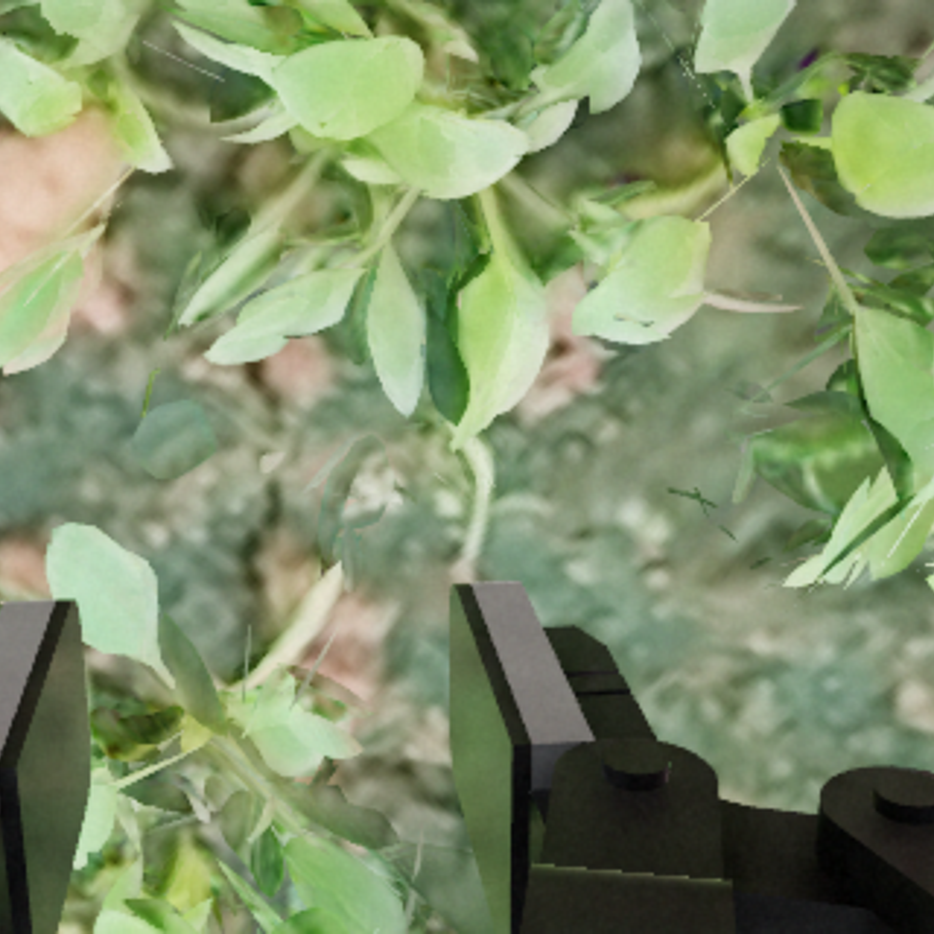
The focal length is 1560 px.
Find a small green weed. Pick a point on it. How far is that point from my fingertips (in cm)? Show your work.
Where the fingertips would meet: pixel (269, 702), depth ≈ 15.5 cm
Small green weed: pixel (109, 623), depth ≈ 25.6 cm
Forward = object depth - fingertip depth = 25.6 - 15.5 = 10.1 cm
Right of the fingertips ≈ -3.2 cm
Down from the fingertips ≈ 0.2 cm
Distance = √(forward² + right² + down²) = √(10.1² + (-3.2)² + 0.2²) = 10.6 cm
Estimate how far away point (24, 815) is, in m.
0.123
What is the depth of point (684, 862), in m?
0.104
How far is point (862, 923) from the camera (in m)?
0.108
